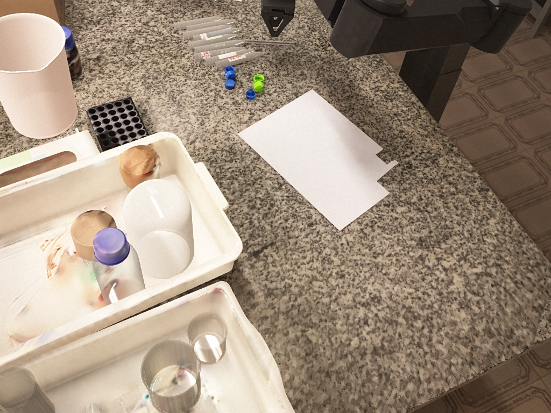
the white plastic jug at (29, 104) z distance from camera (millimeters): 1080
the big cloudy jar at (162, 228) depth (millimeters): 888
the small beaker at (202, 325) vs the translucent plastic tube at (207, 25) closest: small beaker
